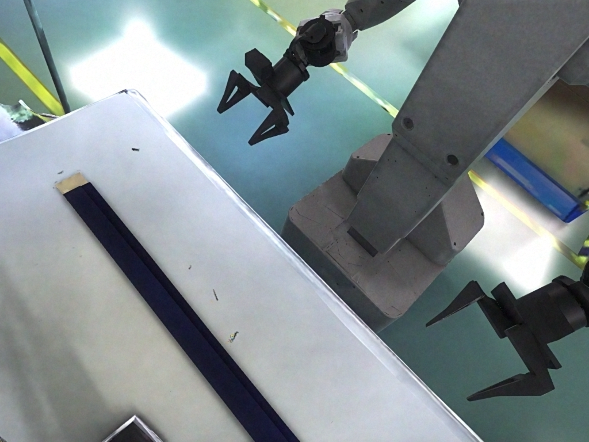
What depth does the camera see the spot at 114,175 at? Tell me briefly. Close to 64.5 cm.
Is the distance from the camera to the spot at 363,290 smaller than the distance from the camera to the spot at 81,385? Write 1 for yes and 0 for no. 0
Which is the closer of the two, the spot at 400,163 or the spot at 122,254? Tell me briefly. The spot at 122,254 is closer to the camera.
Between the spot at 122,254 and the spot at 81,385, how far is it? Tell me briefly. Just about 17.3 cm.
Depth to the spot at 370,361, please. Tell me briefly. 57.8 cm or so.
Let me know whether the spot at 120,338 is farther from the camera than 100 cm. Write 1 for yes and 0 for no. 0
The spot at 114,175 to the spot at 370,361, how far? Tell me briefly. It comes to 48.1 cm.
